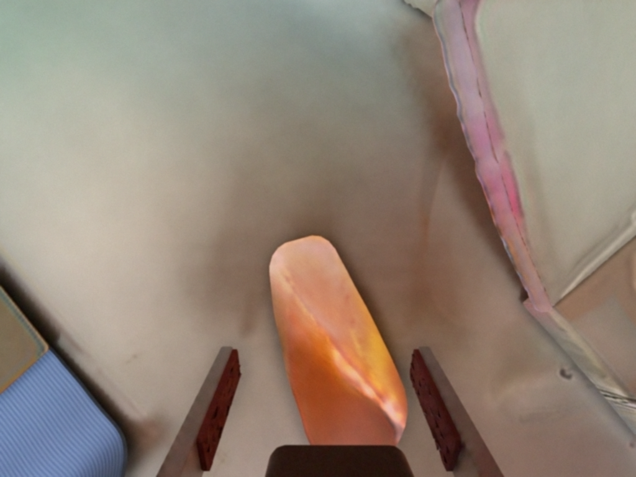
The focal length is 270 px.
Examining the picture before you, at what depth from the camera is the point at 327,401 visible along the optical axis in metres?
0.13

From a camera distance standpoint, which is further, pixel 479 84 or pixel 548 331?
pixel 548 331

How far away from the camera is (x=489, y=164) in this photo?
10.5 centimetres

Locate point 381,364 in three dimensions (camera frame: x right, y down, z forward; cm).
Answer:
(3.2, 6.4, 13.5)

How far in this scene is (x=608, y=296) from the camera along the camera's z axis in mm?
133

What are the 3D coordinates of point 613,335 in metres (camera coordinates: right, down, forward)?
(0.144, 0.047, 0.130)

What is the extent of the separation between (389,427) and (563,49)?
0.17 meters

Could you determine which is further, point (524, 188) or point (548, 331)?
point (548, 331)

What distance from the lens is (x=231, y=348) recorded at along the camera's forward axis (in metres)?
0.12

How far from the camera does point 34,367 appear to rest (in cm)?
14.0

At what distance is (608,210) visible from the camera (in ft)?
0.43

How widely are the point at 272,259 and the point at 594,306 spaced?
164 mm

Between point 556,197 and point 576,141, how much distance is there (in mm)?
24

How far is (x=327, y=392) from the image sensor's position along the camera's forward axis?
0.13 metres

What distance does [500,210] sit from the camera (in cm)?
11.4

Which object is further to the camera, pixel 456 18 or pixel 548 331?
pixel 548 331

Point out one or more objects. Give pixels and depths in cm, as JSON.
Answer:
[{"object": "orange rounded slab", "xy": [348, 377], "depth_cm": 13.5}]

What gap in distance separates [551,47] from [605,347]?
5.41 inches
